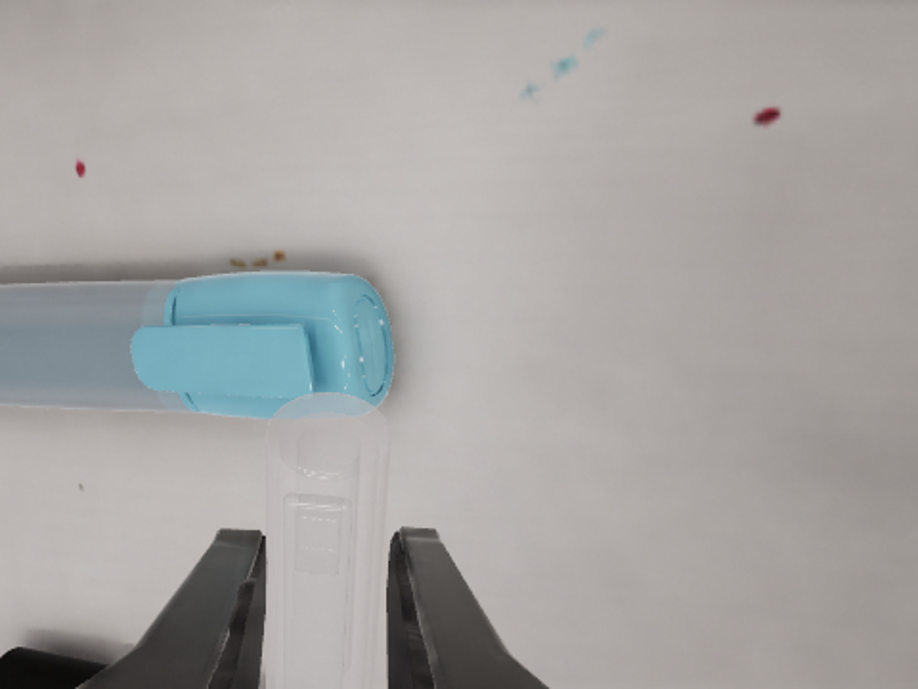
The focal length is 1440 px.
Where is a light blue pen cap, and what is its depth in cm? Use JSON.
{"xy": [303, 330], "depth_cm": 23.1}
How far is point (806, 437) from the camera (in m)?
0.205
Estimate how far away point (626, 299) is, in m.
0.216
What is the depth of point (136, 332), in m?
0.255
